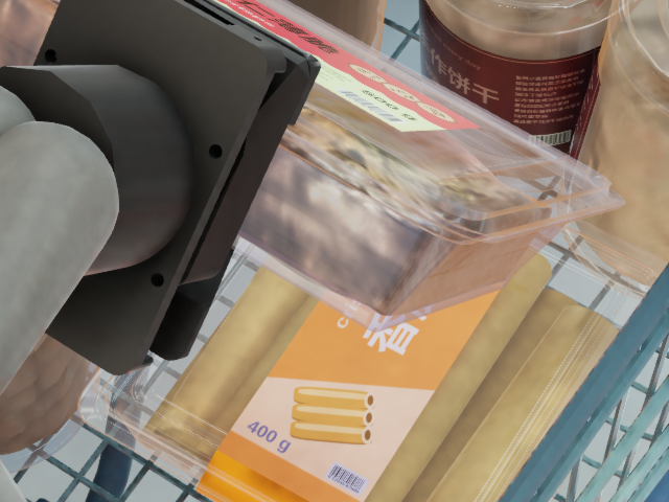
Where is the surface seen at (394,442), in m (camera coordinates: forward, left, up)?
(0.965, -0.027, -0.088)

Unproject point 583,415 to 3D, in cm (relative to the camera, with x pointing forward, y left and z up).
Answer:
(72.3, -8.5, -5.6)

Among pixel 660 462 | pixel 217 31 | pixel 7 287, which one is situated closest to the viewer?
pixel 7 287

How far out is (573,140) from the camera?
3.394 feet

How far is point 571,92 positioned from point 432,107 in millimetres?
298

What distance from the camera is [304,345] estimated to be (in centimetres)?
99.3

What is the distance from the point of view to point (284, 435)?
0.969m

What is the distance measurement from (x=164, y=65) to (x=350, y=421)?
419mm

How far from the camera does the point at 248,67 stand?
1.860 feet

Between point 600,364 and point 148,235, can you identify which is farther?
point 600,364

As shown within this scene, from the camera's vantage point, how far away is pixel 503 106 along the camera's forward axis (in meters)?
1.028

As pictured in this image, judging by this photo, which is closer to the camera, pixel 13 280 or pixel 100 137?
pixel 13 280

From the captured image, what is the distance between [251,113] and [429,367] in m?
0.429

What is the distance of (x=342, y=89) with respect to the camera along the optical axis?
690 mm

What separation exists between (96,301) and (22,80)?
0.077 metres

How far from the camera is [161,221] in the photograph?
56.5cm

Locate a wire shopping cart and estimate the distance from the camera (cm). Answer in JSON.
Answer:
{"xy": [536, 475], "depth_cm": 72.1}

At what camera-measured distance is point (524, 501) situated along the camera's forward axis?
28.39 inches
